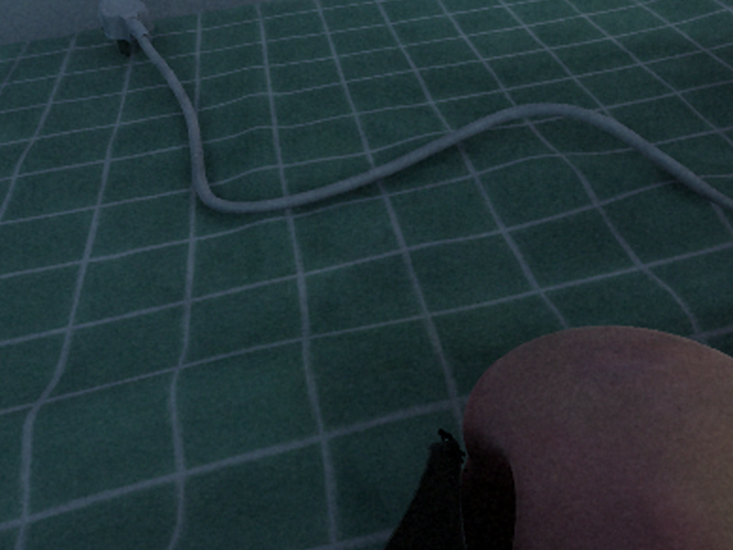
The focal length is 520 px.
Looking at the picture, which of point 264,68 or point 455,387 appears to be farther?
point 264,68

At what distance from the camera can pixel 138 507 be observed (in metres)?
0.18

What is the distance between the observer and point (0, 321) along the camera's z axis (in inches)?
9.22

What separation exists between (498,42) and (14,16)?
37.1cm

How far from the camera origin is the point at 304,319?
0.21 meters

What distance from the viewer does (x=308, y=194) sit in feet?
0.83

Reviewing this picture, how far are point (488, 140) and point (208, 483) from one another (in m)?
0.21

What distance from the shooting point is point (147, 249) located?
0.830ft

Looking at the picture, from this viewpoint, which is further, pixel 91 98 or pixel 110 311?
pixel 91 98

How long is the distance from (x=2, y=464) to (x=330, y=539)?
11.1cm

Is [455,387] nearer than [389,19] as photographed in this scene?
Yes

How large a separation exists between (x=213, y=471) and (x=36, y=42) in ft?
1.28

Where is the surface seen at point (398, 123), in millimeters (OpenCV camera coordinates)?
(20, -88, 293)

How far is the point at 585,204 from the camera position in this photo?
0.23 meters

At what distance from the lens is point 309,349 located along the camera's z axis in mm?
194

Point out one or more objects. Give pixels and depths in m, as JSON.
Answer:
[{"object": "white power cord", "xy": [115, 19], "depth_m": 0.355}]

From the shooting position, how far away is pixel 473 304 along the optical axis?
0.675ft

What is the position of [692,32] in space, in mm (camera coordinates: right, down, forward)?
(226, -167, 328)
